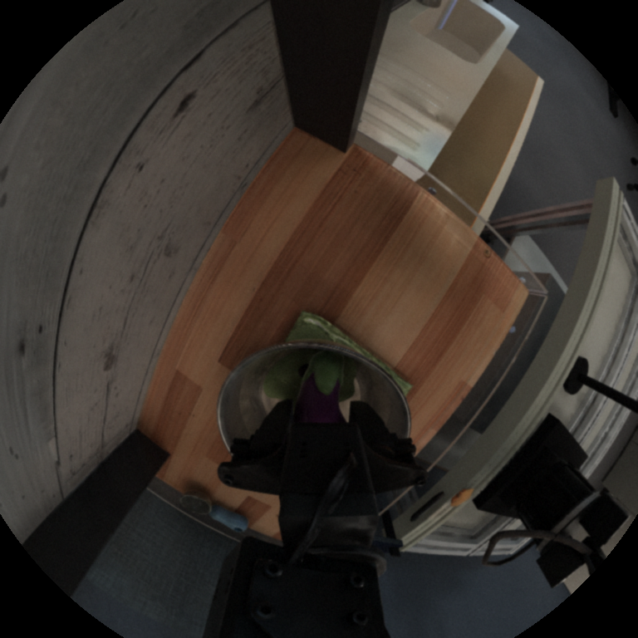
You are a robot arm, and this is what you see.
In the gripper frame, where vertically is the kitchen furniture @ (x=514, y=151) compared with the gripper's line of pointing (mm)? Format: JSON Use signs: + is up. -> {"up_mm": 274}
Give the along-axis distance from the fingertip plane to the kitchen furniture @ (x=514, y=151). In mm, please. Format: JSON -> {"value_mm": 111}
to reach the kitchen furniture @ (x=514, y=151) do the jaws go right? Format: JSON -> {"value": true}
